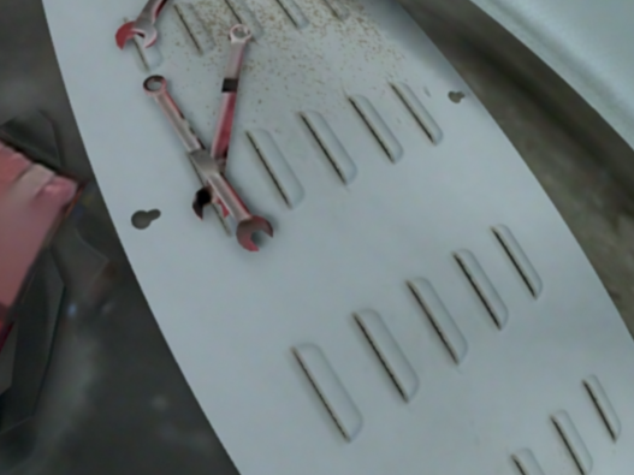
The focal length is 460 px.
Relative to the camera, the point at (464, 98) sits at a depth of 343 mm.
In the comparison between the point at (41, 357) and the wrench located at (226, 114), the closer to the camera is the point at (41, 357).
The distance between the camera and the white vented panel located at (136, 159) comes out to 256 mm.
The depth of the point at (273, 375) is 232 mm.
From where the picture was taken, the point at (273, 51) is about 311 mm away.
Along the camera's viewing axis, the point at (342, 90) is 313 mm out.
